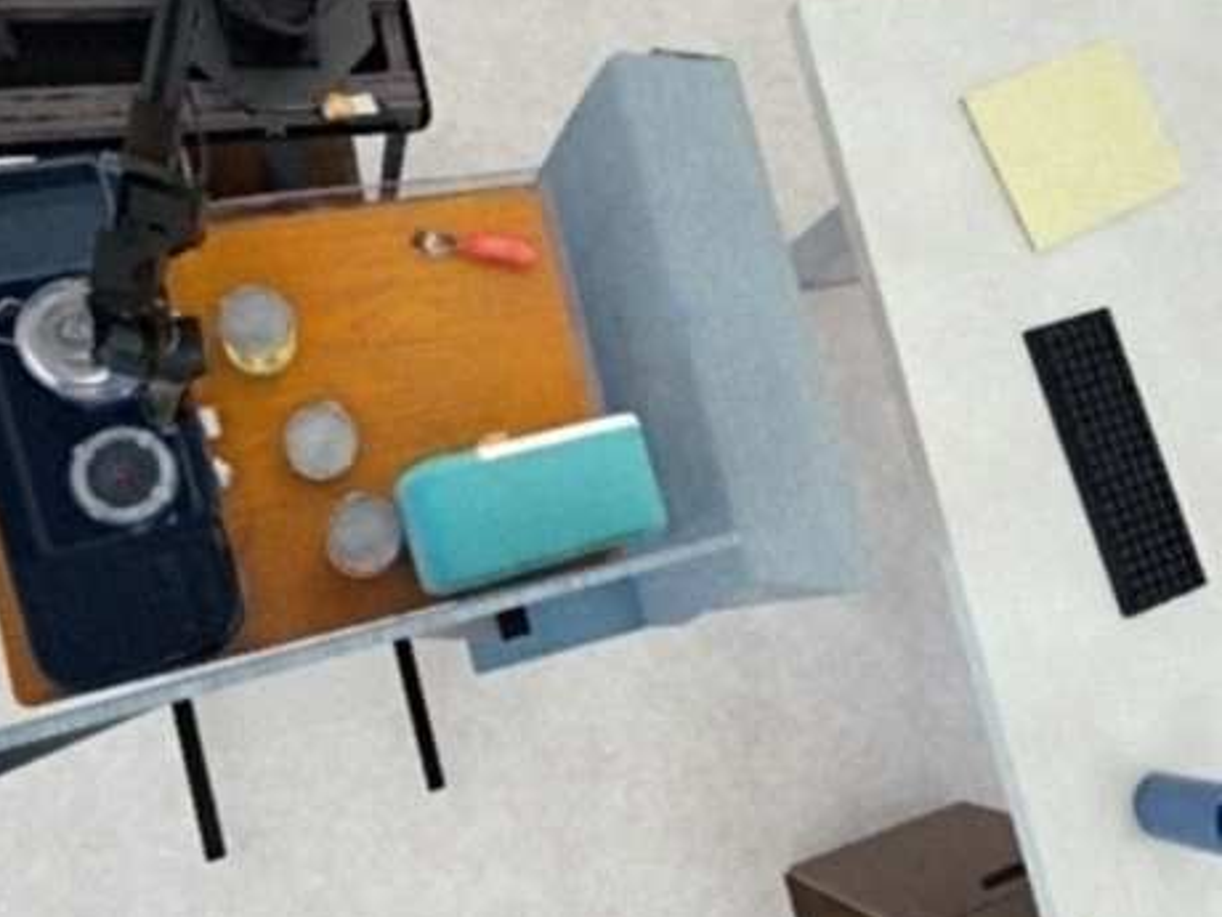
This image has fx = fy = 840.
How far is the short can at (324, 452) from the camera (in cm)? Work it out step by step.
Actual span ≈ 7.0 cm
Opposite edges: (310, 406), (333, 478)
Span in the image = √((333 - 310)² + (478 - 406)²) = 76 px
Depth = focal length · actual span / span in the image = 840 · 7.0 / 76 = 77.4 cm
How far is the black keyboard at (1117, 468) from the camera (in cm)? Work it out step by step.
Actual span ≈ 35.6 cm
Opposite edges: (1065, 319), (1165, 603)
Span in the image = √((1165 - 1065)² + (603 - 319)²) = 301 px
Depth = focal length · actual span / span in the image = 840 · 35.6 / 301 = 99.3 cm
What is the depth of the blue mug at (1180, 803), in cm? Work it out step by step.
Actual span ≈ 7.8 cm
Opposite edges: (1174, 844), (1185, 773)
Span in the image = √((1185 - 1174)² + (844 - 773)²) = 72 px
Depth = focal length · actual span / span in the image = 840 · 7.8 / 72 = 91.0 cm
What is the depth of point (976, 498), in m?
0.97
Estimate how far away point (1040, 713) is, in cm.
95.1
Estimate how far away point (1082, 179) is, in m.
1.05
